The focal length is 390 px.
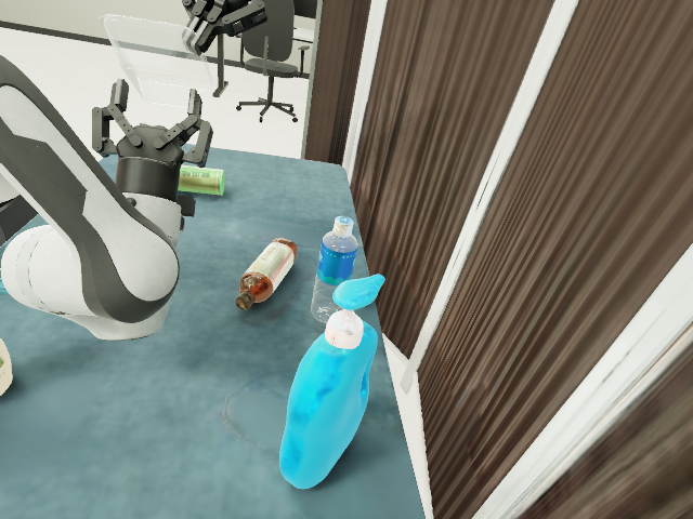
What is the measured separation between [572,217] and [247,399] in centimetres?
61.0

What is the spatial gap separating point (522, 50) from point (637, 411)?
2.600ft

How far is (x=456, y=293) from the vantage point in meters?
1.181

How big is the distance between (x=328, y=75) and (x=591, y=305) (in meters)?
1.367

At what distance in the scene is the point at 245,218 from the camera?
3.211 feet

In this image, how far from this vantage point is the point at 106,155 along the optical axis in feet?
1.712

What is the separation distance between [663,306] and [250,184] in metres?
0.979

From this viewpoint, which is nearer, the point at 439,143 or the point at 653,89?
the point at 653,89

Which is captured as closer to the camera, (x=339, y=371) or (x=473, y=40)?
(x=339, y=371)

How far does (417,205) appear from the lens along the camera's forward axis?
1.271m

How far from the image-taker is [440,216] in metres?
1.208

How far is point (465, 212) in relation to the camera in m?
1.131

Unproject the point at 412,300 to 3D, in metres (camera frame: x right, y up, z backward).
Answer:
(0.234, -0.145, -1.397)

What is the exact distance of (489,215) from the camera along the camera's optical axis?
3.394ft

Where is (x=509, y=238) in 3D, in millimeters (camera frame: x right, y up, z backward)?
(373, 48, -894)

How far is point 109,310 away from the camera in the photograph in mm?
357

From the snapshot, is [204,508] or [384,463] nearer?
[204,508]
